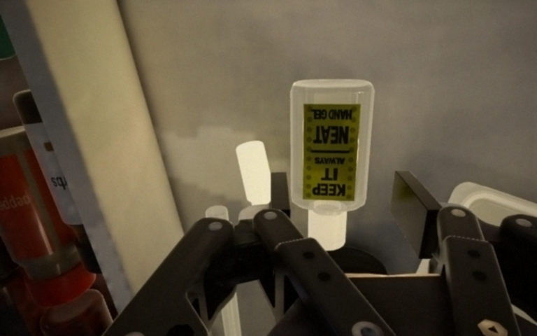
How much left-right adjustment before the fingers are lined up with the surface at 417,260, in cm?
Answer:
6.6 cm to the right or so.
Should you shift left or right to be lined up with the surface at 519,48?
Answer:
Right, I think.
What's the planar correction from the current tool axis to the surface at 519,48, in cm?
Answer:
Shift 9.7 cm to the right and 5.9 cm up.
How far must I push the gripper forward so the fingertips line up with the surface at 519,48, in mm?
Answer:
43 mm ahead.
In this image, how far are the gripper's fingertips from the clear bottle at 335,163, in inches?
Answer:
Around 0.9 in to the clear bottle at 335,163.
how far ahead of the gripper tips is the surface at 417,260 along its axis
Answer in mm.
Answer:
Around 44 mm to go.
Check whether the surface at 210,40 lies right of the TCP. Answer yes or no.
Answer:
no
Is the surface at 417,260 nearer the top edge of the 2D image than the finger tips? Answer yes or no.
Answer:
No.
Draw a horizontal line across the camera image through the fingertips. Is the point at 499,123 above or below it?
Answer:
In the camera image, the point at 499,123 is above the fingertips.
